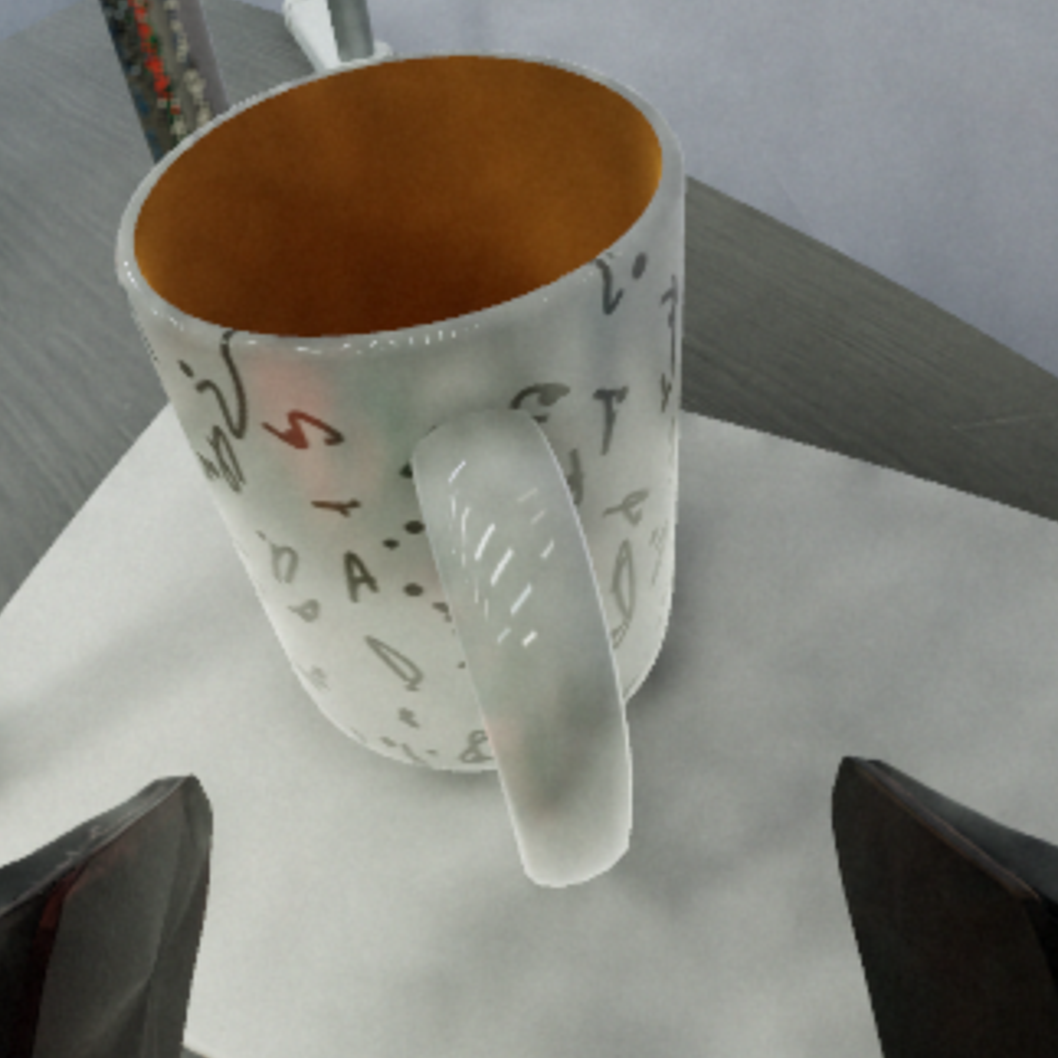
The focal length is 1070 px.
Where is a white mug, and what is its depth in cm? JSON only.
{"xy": [434, 312], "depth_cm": 22.4}
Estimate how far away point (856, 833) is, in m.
0.139
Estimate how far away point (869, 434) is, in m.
0.365
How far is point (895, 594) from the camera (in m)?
0.246
